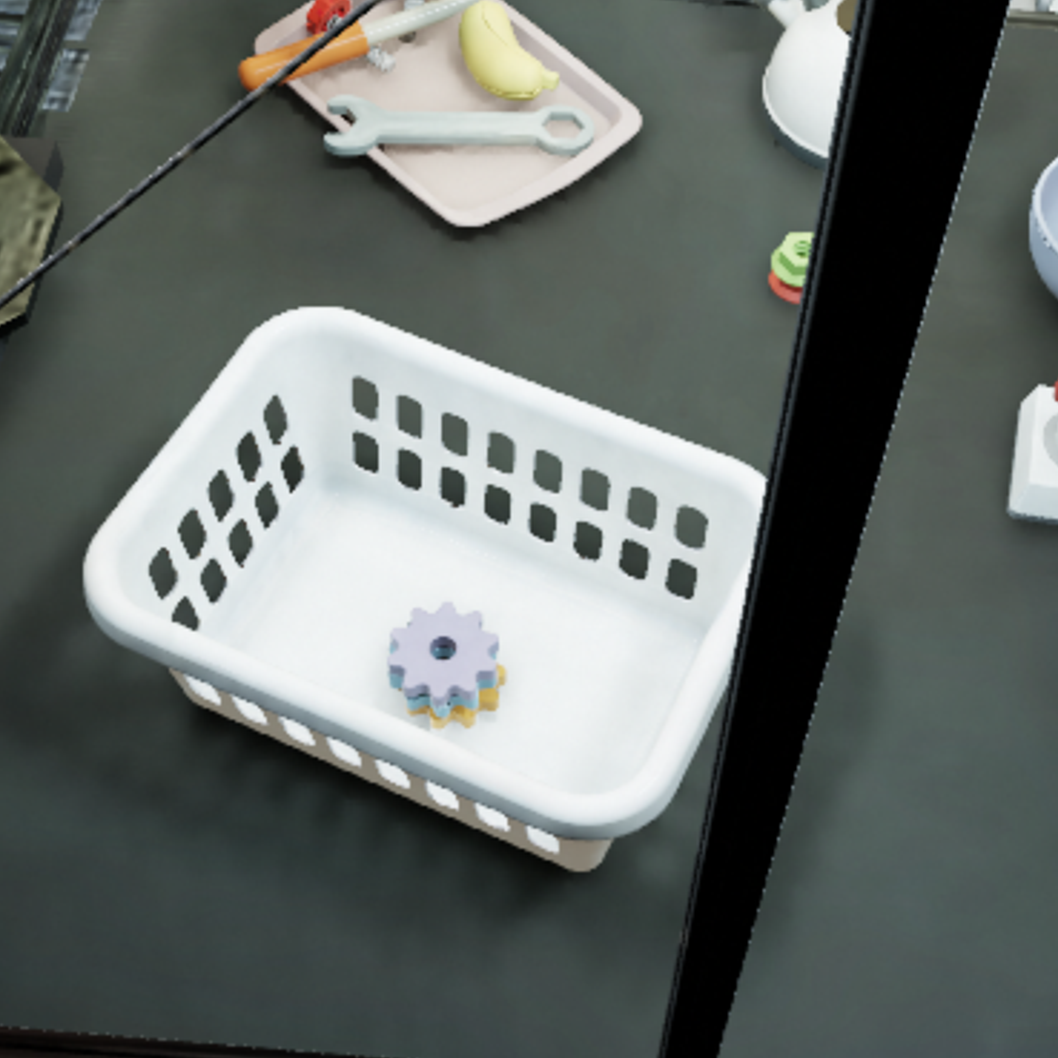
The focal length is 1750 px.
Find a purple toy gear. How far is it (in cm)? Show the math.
Pixel: (474, 655)
Edge pixels: (395, 650), (495, 660)
Size in the image = sqrt((495 - 395)^2 + (660 - 650)^2) = 100 px
True size ≈ 4.8 cm
Depth = focal length * true size / size in the image = 1750 * 4.8 / 100 = 84.0 cm
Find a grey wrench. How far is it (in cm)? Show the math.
Pixel: (471, 130)
Edge pixels: (352, 124), (592, 127)
Size in the image = sqrt((592 - 352)^2 + (127 - 124)^2) = 240 px
True size ≈ 14.4 cm
Depth = focal length * true size / size in the image = 1750 * 14.4 / 240 = 105.0 cm
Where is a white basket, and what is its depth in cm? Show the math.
Pixel: (308, 669)
Edge pixels: (340, 768), (514, 376)
Size in the image = sqrt((514 - 340)^2 + (768 - 376)^2) = 429 px
True size ≈ 20.3 cm
Depth = focal length * true size / size in the image = 1750 * 20.3 / 429 = 82.8 cm
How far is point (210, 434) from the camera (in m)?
0.803
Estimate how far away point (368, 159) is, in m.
1.058
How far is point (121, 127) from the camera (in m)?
1.066
